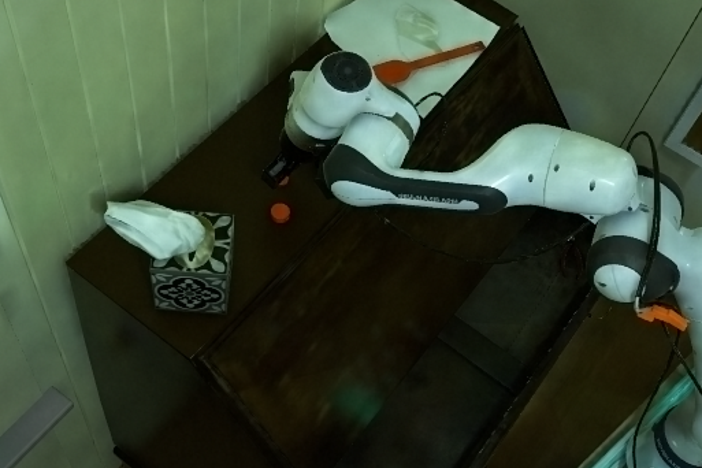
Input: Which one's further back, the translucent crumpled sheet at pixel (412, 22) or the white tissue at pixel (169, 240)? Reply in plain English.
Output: Out of the translucent crumpled sheet at pixel (412, 22) and the white tissue at pixel (169, 240), the one further from the camera is the translucent crumpled sheet.
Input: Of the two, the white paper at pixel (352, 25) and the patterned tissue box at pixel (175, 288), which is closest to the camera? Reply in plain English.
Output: In this photo, of the white paper at pixel (352, 25) and the patterned tissue box at pixel (175, 288), the one closer to the camera is the patterned tissue box.
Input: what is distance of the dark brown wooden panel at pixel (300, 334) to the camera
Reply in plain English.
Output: The distance between the lens and the dark brown wooden panel at pixel (300, 334) is 1.55m.
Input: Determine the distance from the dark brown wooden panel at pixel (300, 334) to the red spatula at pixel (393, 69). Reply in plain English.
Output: A string stretched from the dark brown wooden panel at pixel (300, 334) to the red spatula at pixel (393, 69) would measure 0.56m.
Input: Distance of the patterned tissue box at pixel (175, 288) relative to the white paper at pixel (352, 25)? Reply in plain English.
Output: The real-world distance between the white paper at pixel (352, 25) and the patterned tissue box at pixel (175, 288) is approximately 0.71m.
